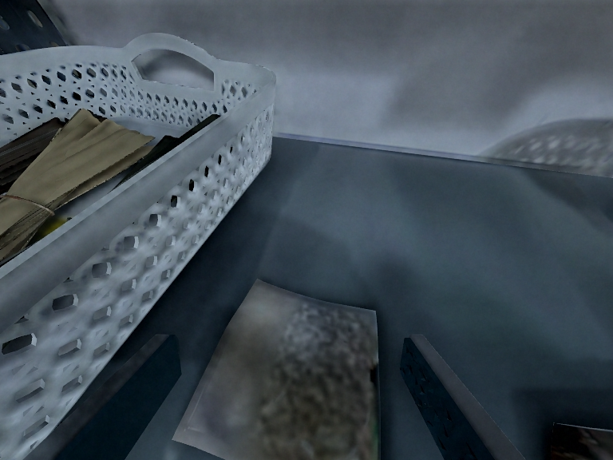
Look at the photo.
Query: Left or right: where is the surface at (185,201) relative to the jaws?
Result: Left
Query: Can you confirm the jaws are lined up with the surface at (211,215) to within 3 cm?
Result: No
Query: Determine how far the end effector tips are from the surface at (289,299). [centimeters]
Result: 3.1 cm
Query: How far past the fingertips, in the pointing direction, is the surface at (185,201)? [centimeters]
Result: 2.9 cm
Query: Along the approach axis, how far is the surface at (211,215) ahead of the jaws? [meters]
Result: 0.056 m
